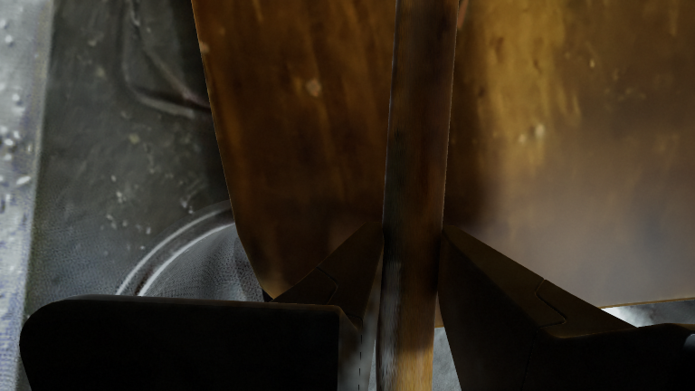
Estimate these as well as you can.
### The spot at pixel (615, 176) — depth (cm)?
14.7

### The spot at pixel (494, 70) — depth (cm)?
14.3

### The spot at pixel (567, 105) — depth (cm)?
14.4

